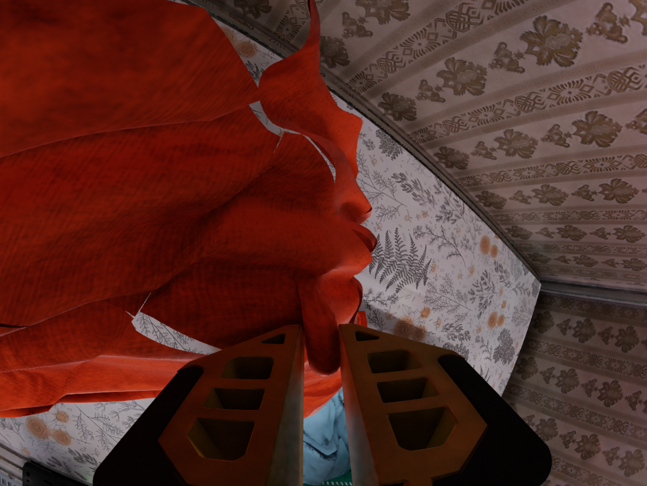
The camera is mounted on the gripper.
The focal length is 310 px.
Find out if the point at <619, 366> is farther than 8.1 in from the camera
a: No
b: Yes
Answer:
b
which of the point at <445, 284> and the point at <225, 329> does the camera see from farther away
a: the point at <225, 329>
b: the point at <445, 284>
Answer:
b
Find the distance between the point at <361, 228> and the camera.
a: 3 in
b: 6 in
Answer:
b
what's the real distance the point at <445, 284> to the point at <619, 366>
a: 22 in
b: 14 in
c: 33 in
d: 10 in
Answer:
a
